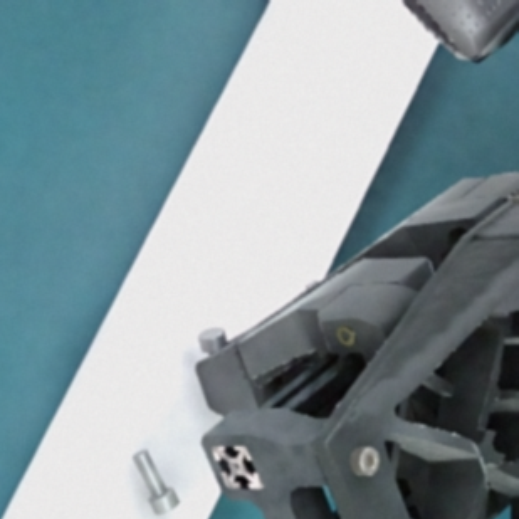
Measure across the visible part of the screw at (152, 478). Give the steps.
Real size ≈ 1.6 cm
Endpoints: (139, 451), (169, 511)
Apparent size = √((169 - 139)² + (511 - 451)²) = 67 px
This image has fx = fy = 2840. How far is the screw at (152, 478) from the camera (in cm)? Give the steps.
Distance from the camera = focal length × real size / apparent size = 2840 × 1.6 / 67 = 67.8 cm
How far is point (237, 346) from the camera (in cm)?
64.9
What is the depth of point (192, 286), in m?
0.683
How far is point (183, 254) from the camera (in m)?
0.682
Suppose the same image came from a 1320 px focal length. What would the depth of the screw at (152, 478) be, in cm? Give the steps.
Distance from the camera = focal length × real size / apparent size = 1320 × 1.6 / 67 = 31.5 cm
